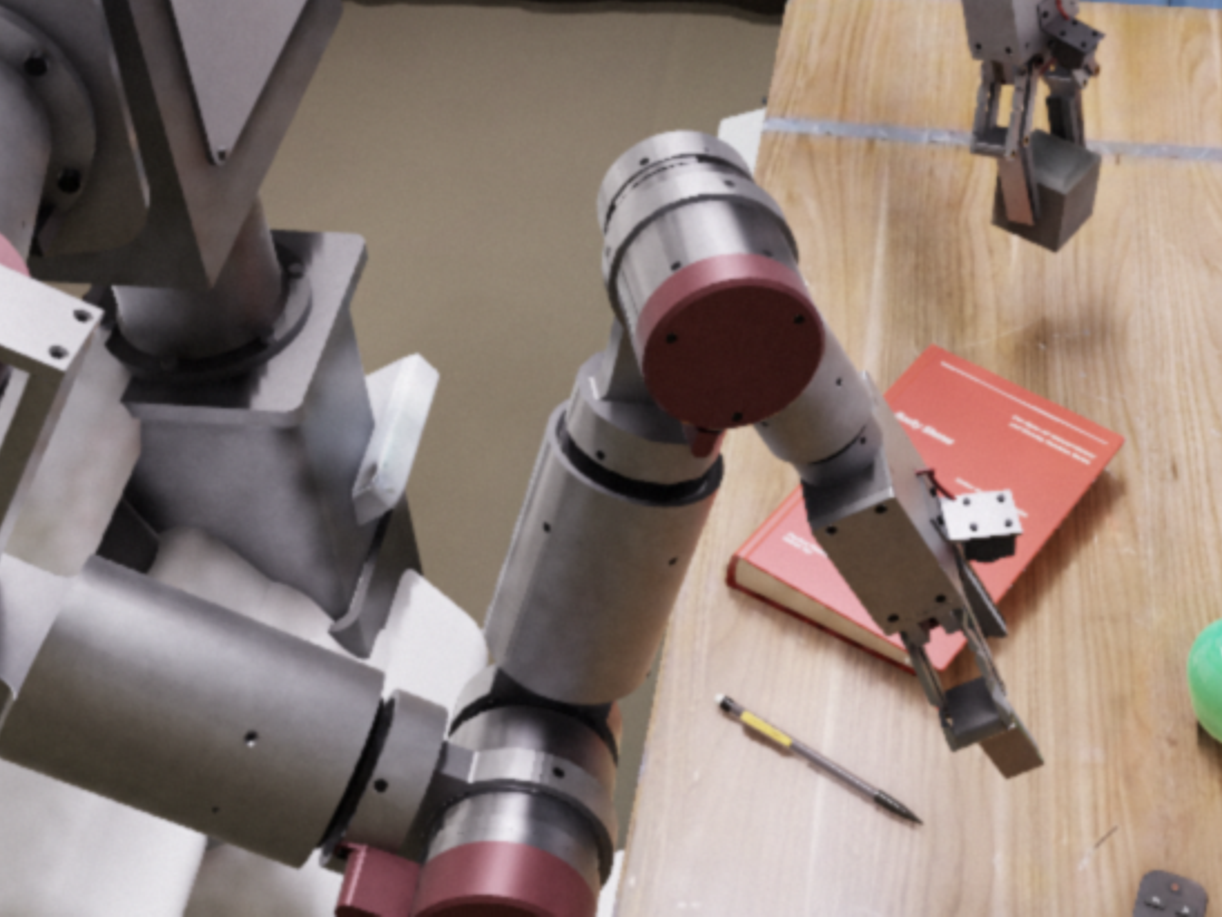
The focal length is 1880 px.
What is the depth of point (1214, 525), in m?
1.276
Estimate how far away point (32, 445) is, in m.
0.650
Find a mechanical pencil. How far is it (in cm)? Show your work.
Position in the image: (828, 764)
Edges: (716, 697), (922, 823)
Size in pixels = sqrt((922 - 716)^2 + (823 - 697)^2) = 241 px
True size: about 15.0 cm
Depth = focal length * true size / size in pixels = 1880 * 15.0 / 241 = 117.0 cm
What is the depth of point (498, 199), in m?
2.894
